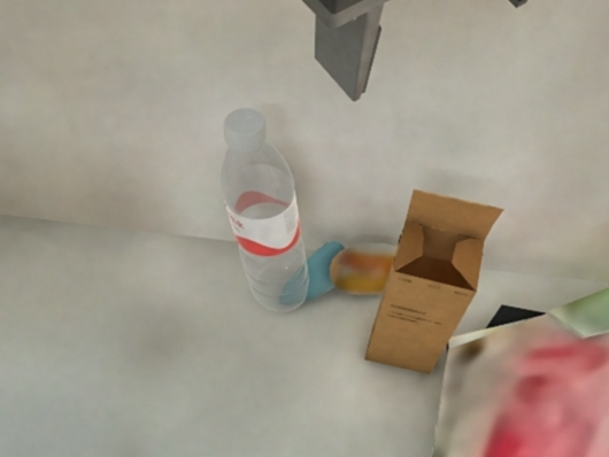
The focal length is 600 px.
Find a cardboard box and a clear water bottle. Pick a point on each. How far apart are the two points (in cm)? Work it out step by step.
Cardboard box: pixel (454, 227), depth ≈ 45.8 cm
Clear water bottle: pixel (259, 237), depth ≈ 48.1 cm
Gap in the image plane ≈ 15.3 cm
Depth gap = 48.1 − 45.8 = 2.3 cm
Straight-line distance = √(gap in the image plane² + depth gap²) = √(15.3² + 2.3²) = 15.5 cm
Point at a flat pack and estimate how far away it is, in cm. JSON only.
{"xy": [500, 441], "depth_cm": 47.0}
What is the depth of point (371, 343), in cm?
53.6
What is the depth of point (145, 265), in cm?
60.1
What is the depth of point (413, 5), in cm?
38.9
